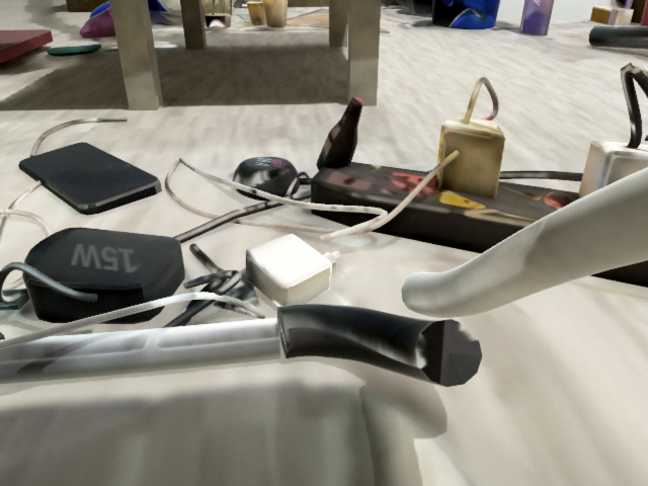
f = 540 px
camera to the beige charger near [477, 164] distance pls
410 mm.
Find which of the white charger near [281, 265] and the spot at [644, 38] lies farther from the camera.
The spot at [644, 38].
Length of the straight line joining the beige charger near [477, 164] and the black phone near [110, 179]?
334 mm.
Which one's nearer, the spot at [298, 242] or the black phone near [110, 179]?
The spot at [298, 242].
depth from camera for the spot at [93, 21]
1257 mm.
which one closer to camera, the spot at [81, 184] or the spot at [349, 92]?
The spot at [81, 184].
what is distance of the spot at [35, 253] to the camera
356 mm.
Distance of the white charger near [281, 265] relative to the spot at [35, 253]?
161 mm.
